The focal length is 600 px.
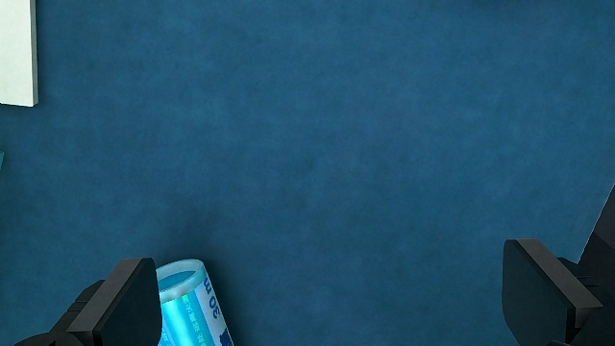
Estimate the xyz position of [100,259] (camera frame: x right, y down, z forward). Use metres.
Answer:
(-0.135, 0.056, 0.388)

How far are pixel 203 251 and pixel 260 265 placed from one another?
0.038 m

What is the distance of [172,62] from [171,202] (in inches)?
3.44

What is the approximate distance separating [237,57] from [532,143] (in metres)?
0.185

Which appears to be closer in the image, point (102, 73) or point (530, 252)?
point (530, 252)

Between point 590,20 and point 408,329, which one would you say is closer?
point 590,20

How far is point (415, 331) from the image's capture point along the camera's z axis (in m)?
0.398

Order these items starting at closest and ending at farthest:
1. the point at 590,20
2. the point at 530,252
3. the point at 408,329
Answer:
the point at 530,252
the point at 590,20
the point at 408,329

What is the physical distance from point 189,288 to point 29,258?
0.394 ft

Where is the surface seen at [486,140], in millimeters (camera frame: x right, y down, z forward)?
(109, -20, 361)

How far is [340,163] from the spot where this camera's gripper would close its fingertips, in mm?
217

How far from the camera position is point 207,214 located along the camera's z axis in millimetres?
378

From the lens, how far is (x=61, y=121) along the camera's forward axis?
1.192ft

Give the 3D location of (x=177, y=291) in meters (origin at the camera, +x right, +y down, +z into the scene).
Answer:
(-0.076, 0.069, 0.346)

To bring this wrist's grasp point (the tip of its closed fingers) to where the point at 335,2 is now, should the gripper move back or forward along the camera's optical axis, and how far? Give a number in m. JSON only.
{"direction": "forward", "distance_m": 0.187}

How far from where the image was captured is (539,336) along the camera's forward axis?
123 millimetres

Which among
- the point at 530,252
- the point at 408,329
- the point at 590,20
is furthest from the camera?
the point at 408,329

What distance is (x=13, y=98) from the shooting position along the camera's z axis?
35.2cm

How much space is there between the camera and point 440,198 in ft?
1.220

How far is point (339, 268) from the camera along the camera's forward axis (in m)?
0.387

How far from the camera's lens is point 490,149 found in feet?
1.189

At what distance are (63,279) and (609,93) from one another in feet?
1.186

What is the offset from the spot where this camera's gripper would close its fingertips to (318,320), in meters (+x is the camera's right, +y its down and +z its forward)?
(0.002, 0.073, 0.244)

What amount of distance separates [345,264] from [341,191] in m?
0.050

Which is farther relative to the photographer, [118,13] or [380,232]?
[380,232]

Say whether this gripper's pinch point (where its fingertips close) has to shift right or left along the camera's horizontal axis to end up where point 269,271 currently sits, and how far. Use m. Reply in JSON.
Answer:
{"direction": "left", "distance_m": 0.030}

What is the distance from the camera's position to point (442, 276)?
15.22 inches
